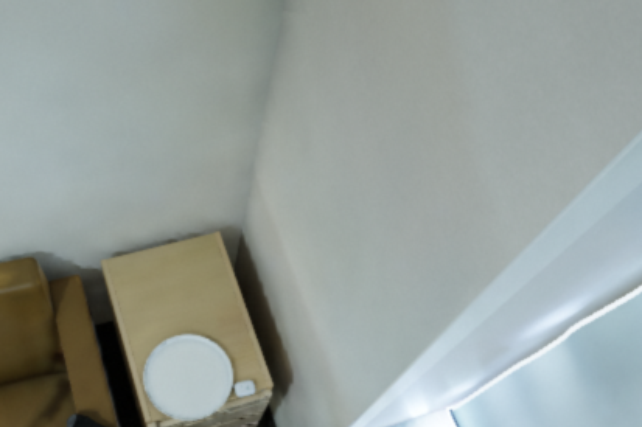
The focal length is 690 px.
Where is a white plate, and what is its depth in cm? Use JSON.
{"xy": [202, 387], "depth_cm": 202.7}
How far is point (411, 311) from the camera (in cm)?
126.5
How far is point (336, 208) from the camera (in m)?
1.490
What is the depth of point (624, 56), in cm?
67.1
